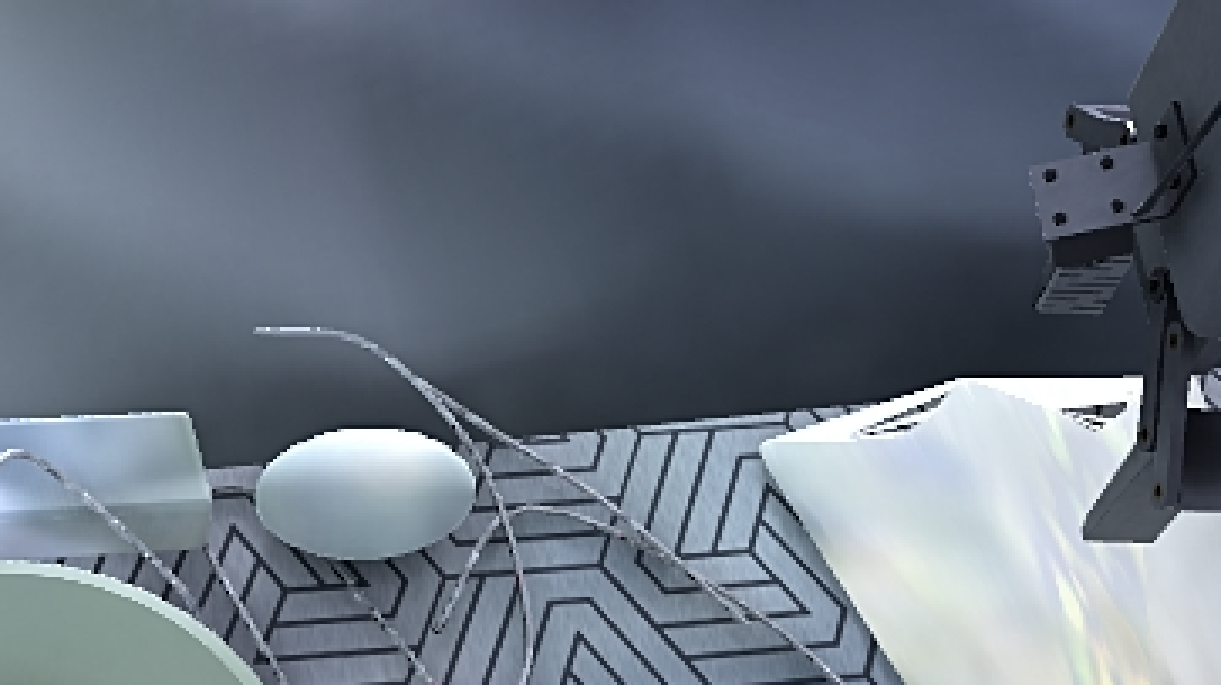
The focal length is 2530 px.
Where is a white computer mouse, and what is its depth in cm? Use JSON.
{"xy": [345, 517], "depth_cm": 86.9}
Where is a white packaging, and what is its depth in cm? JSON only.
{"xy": [1000, 602], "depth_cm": 90.1}
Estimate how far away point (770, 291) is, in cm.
119.4
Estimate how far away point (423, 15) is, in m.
1.297
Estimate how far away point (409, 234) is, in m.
1.247
